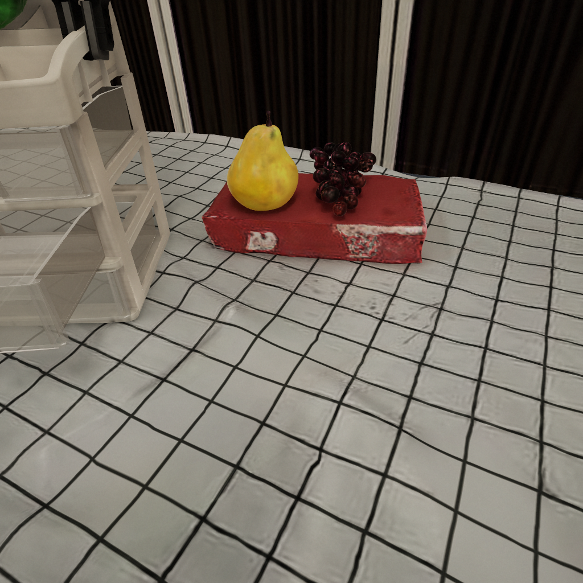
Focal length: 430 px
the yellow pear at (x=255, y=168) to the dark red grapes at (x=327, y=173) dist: 9.1 cm
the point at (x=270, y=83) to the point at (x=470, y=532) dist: 89.2 cm
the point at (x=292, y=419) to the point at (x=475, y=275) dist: 26.2 cm
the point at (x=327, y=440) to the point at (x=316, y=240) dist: 23.1 cm
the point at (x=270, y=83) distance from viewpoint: 91.1 cm
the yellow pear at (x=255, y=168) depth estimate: 42.7 cm
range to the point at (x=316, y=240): 47.2 cm
